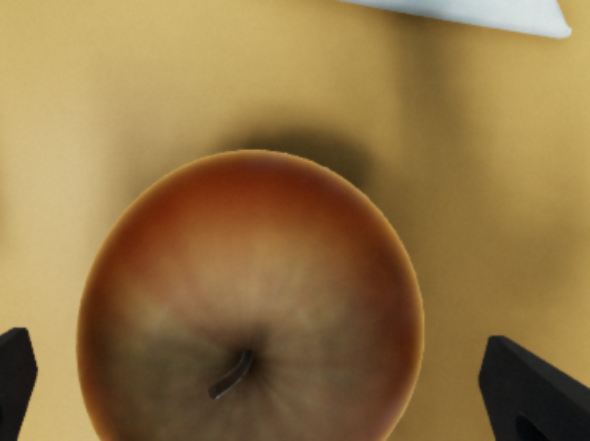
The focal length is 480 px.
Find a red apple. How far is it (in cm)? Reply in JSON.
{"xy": [265, 306], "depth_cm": 8.9}
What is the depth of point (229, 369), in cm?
9.2
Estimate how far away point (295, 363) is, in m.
0.090
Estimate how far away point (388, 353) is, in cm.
9.1
